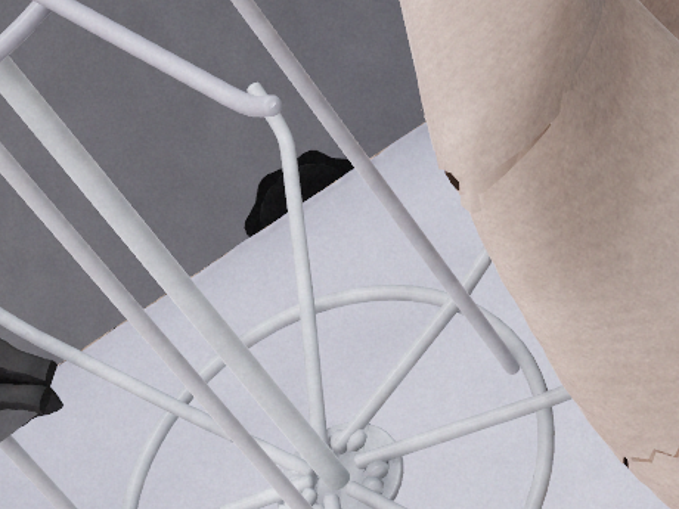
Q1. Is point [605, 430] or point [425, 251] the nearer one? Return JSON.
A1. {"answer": "point [605, 430]"}

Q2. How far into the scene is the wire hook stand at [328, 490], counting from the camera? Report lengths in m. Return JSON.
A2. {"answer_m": 0.837}

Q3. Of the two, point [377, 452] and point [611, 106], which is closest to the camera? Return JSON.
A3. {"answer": "point [611, 106]"}

